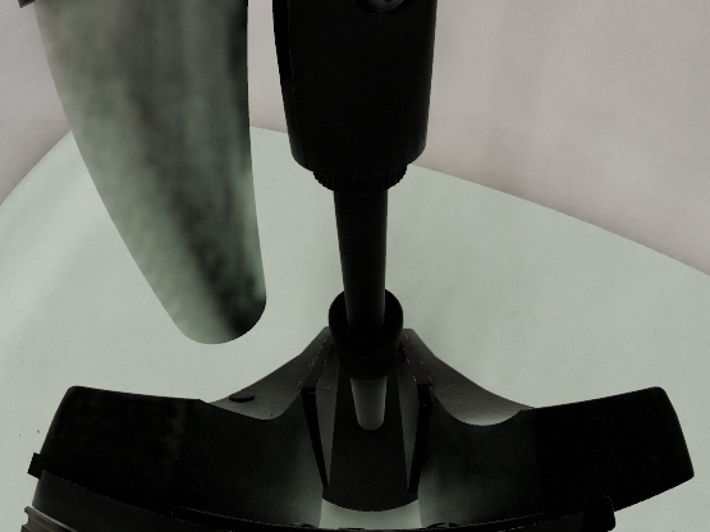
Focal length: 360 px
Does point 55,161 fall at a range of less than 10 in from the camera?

No.

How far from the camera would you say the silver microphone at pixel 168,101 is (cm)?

The depth is 3.3 cm.

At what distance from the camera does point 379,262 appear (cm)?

8.7 cm from the camera.

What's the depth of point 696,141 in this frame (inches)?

I'd say 7.3 in.

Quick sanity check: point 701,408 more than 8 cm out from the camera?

Yes.

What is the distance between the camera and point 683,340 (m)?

Around 0.221 m.

